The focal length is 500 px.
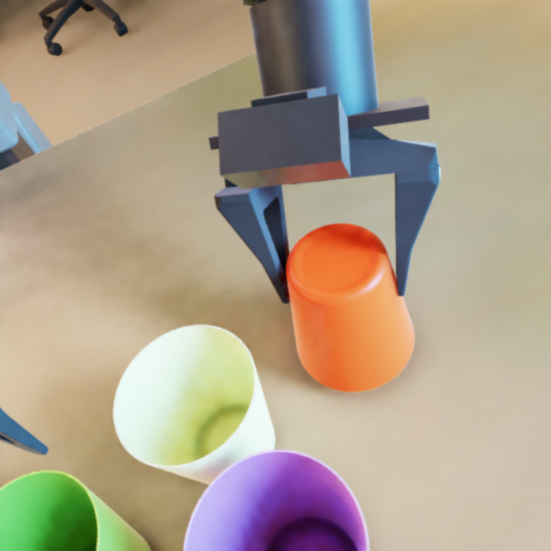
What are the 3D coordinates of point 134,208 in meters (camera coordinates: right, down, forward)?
(-0.138, -0.065, 0.495)

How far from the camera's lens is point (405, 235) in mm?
251

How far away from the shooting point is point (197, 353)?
30.0 cm

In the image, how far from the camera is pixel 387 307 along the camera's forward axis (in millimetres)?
273

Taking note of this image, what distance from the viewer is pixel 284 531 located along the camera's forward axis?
0.29 m

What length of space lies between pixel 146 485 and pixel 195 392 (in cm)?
6.8

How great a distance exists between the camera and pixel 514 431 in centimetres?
28.8

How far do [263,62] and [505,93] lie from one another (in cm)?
31.7

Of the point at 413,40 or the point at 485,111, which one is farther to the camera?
the point at 413,40

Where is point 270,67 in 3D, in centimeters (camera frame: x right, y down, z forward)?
(-0.2, -9.7, 23.5)

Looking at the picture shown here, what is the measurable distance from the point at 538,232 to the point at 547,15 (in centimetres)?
29.1

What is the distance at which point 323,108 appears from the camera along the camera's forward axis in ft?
0.54

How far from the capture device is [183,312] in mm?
401

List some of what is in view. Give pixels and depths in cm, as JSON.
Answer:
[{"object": "pale yellow plastic cup", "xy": [173, 416], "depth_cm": 31.2}, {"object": "red plastic cup", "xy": [354, 349], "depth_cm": 28.2}]

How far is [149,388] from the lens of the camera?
0.959 feet

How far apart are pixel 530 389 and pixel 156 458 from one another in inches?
8.67

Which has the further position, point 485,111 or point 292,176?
point 485,111
